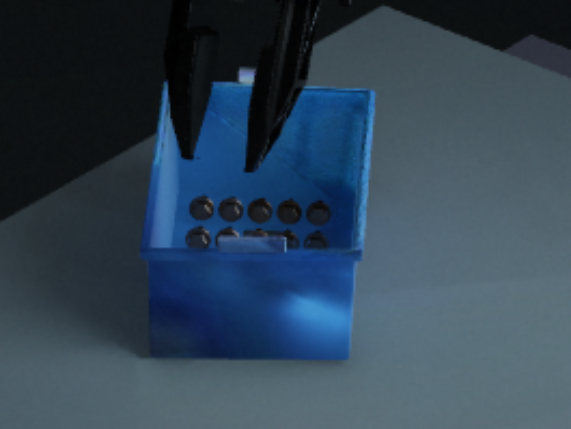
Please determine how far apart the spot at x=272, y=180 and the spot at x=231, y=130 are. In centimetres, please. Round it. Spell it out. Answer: Three centimetres
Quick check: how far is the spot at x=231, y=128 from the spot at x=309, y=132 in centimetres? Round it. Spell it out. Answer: Three centimetres
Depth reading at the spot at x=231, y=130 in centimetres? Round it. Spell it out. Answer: Two hundred eleven centimetres
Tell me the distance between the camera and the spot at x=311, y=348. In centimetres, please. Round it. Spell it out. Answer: Two hundred centimetres
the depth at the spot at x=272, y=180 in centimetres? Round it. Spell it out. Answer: Two hundred twelve centimetres
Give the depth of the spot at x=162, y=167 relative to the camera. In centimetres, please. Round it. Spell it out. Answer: Two hundred four centimetres
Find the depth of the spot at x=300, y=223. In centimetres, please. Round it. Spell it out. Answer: Two hundred ten centimetres
